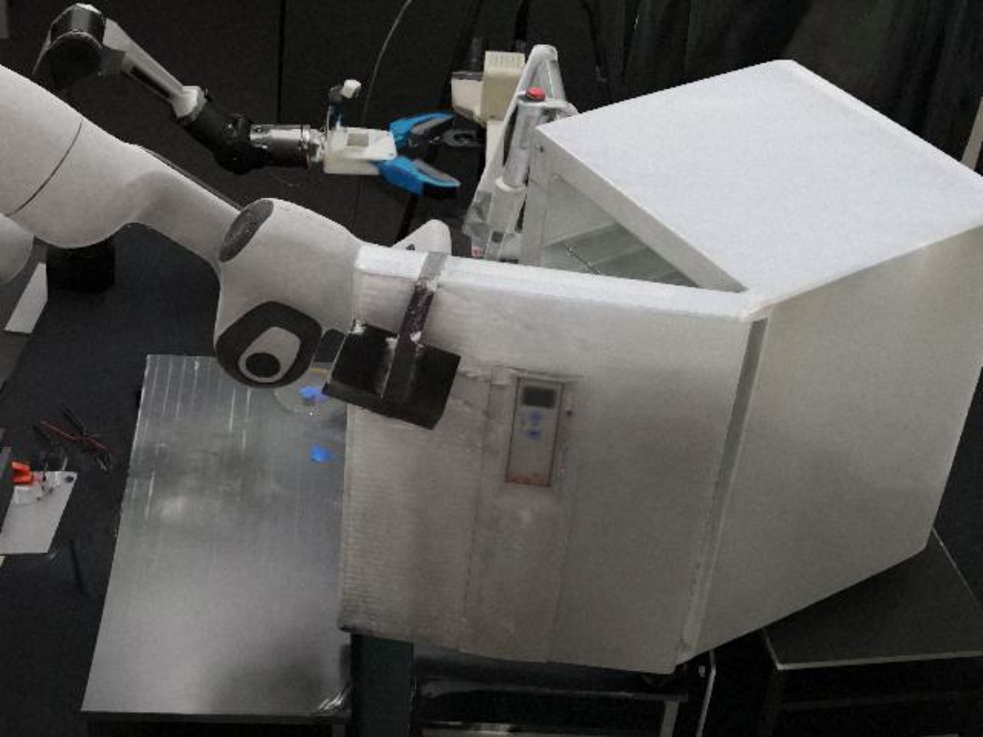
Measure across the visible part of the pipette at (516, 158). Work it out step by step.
True size ≈ 15.0 cm
Endpoints: (488, 210), (550, 98)
Apparent size = √((550 - 488)² + (210 - 98)²) = 128 px
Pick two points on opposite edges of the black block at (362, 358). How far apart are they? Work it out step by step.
True size ≈ 7.2 cm
Endpoints: (347, 403), (374, 327)
Apparent size = √((374 - 347)² + (403 - 327)²) = 81 px
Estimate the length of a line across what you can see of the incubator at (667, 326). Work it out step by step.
True size ≈ 59.2 cm
Endpoints: (650, 684), (679, 85)
Apparent size = √((679 - 650)² + (684 - 85)²) = 600 px
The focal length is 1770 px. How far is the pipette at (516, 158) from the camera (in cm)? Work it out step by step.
Depth = focal length · true size / apparent size = 1770 · 15.0 / 128 = 207.4 cm
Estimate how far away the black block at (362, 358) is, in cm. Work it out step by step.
Depth = focal length · true size / apparent size = 1770 · 7.2 / 81 = 157.3 cm
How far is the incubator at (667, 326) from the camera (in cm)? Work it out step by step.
Depth = focal length · true size / apparent size = 1770 · 59.2 / 600 = 174.6 cm
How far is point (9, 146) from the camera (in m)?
1.47
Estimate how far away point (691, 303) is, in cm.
148.6
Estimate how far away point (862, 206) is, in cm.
163.2
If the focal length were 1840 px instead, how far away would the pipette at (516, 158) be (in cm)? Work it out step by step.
Depth = focal length · true size / apparent size = 1840 · 15.0 / 128 = 215.6 cm
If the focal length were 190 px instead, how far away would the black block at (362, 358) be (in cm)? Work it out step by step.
Depth = focal length · true size / apparent size = 190 · 7.2 / 81 = 16.9 cm
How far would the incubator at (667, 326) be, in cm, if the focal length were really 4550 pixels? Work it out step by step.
Depth = focal length · true size / apparent size = 4550 · 59.2 / 600 = 448.9 cm
